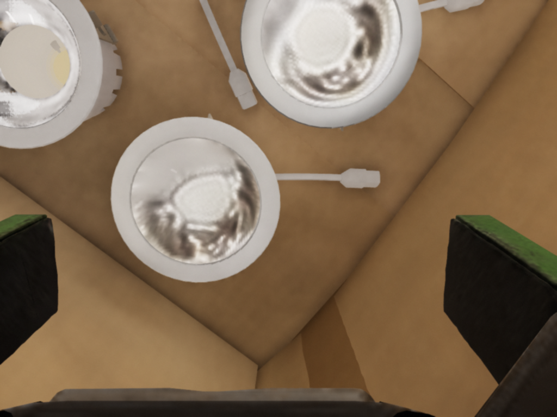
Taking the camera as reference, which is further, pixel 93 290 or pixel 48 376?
pixel 93 290

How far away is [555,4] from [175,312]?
22.9 cm

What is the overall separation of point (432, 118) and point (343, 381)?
129 mm

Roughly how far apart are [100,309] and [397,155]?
6.17 inches

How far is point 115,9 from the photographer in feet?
0.690

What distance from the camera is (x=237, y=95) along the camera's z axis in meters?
0.215

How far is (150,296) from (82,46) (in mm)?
123

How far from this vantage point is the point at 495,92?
210 mm

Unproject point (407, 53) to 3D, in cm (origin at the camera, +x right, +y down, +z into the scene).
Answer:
(4.7, -5.6, 16.6)

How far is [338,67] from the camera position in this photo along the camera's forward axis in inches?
7.22

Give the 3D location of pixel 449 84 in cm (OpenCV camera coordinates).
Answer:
(8.1, -5.9, 21.8)

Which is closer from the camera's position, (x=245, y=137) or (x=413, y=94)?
(x=245, y=137)

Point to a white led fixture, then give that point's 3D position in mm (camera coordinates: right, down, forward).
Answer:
[248,98], at (-14, -52, 215)

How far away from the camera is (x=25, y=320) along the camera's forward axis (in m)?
0.092

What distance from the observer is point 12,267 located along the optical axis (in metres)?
0.086

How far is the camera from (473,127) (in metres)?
0.212

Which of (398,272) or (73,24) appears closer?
(73,24)

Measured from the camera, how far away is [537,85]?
7.42 inches
